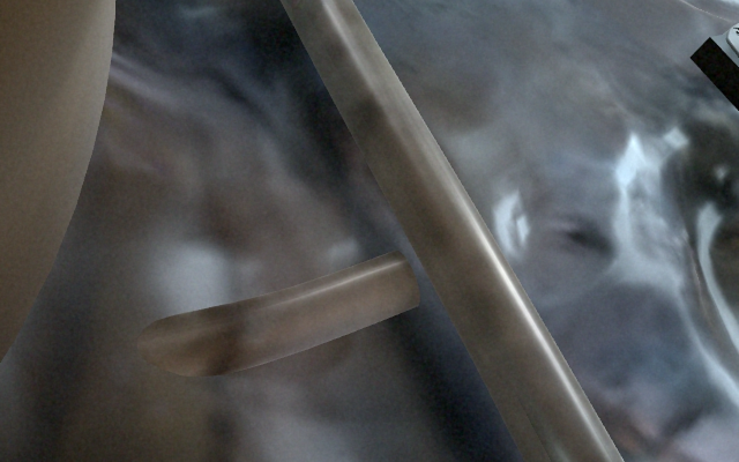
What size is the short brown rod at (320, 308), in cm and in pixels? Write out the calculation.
True size ≈ 14.5 cm
Endpoints: (145, 360), (416, 281)
Size in pixels = √((416 - 145)² + (360 - 281)²) = 282 px
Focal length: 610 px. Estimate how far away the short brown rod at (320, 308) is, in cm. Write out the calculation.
Depth = focal length · true size / size in pixels = 610 · 14.5 / 282 = 31.4 cm
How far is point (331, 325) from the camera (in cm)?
32.4
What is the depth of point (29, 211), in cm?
11.0
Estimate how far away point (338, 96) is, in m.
0.36
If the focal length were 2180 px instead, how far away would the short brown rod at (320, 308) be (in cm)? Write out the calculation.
Depth = focal length · true size / size in pixels = 2180 · 14.5 / 282 = 112.1 cm
